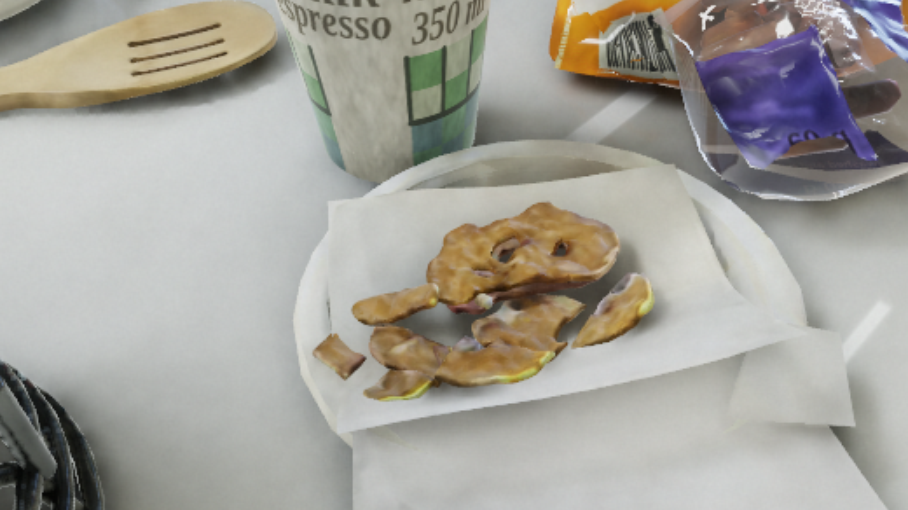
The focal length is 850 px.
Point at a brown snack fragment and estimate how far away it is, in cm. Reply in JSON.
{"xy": [529, 327], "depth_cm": 24.9}
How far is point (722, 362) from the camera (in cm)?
24.3
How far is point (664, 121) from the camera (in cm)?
33.1
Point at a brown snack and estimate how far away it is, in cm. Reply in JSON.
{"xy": [454, 268], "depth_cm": 26.3}
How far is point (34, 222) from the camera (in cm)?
30.9
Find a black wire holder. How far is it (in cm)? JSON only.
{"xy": [49, 441], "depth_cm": 22.6}
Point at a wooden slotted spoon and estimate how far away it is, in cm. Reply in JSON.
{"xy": [189, 28], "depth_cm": 37.4}
